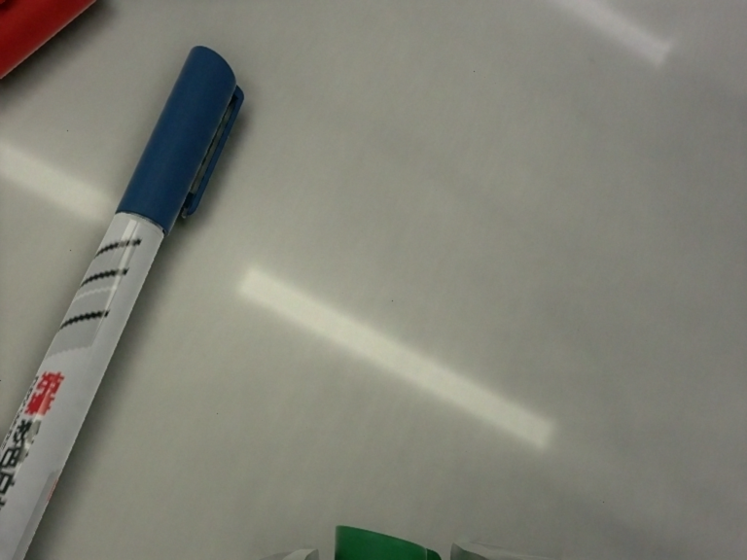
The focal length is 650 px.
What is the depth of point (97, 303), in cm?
11.9
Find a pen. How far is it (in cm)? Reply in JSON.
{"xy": [67, 360], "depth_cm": 11.5}
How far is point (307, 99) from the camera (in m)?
0.16
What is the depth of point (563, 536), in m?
0.14
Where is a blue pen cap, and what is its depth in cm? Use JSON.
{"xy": [159, 191], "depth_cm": 12.8}
